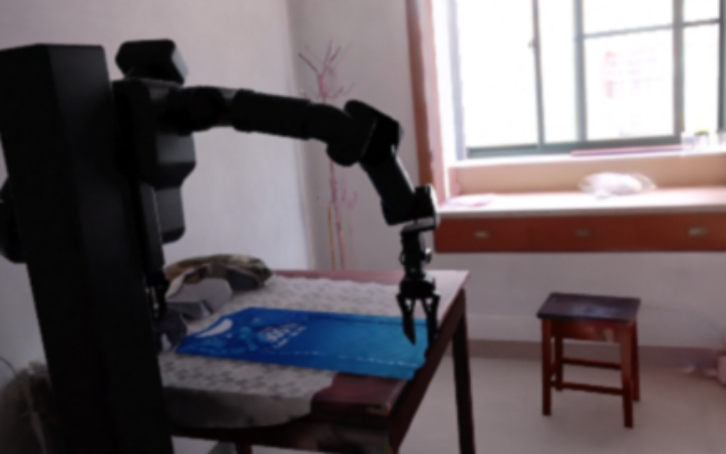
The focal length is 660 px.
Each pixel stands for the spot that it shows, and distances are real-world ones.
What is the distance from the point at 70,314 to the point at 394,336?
32.67 inches

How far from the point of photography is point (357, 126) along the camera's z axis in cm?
134.4

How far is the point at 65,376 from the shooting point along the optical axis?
1.31 metres

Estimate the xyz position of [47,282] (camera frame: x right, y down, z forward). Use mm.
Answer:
(-617, 109, 1268)

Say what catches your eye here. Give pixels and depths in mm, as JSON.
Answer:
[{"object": "wooden window sill drawers", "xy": [509, 237], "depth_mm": 3324}, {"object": "dark wooden stool", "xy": [611, 319], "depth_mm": 2667}]

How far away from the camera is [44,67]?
1.16 meters

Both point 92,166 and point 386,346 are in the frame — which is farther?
point 386,346

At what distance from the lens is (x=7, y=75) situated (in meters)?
1.18

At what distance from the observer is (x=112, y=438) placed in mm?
1311

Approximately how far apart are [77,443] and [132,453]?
4.49 inches

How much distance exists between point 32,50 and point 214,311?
1.11 metres

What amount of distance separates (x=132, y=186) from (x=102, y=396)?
42.8 cm

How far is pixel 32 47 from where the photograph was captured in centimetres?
115.3

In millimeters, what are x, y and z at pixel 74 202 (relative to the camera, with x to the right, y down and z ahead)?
(-541, -45, 1214)

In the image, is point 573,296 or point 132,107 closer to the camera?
point 132,107

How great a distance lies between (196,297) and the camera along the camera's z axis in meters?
2.07

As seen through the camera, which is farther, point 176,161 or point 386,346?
point 386,346

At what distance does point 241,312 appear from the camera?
2068mm
